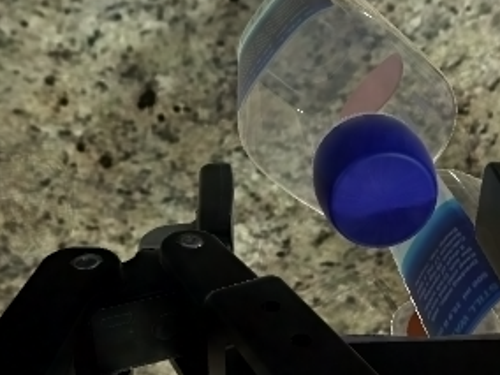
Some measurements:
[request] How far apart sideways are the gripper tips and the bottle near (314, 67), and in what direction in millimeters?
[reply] 8 left
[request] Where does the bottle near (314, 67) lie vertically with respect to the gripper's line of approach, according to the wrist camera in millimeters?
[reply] 26 up
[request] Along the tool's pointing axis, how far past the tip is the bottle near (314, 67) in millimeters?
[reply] 27
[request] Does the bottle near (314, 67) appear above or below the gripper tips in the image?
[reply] above
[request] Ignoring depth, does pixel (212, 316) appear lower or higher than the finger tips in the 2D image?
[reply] lower
